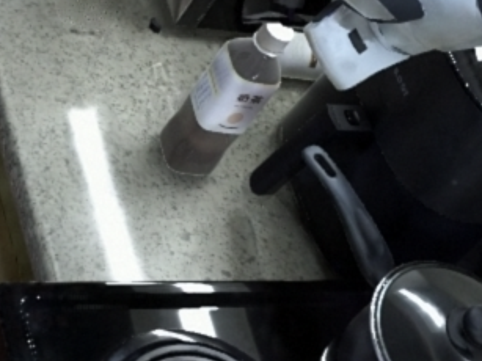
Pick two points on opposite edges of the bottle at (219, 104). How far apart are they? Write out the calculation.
Real size: about 6.8 cm
Endpoints: (194, 86), (248, 126)
Apparent size = sqrt((248 - 194)^2 + (126 - 86)^2) = 67 px
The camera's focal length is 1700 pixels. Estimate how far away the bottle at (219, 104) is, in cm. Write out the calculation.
Distance from the camera = focal length * real size / apparent size = 1700 * 6.8 / 67 = 172.5 cm
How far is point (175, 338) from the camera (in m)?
1.597
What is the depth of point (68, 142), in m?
1.761
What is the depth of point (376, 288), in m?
1.657
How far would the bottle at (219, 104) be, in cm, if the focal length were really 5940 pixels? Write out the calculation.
Distance from the camera = focal length * real size / apparent size = 5940 * 6.8 / 67 = 602.9 cm
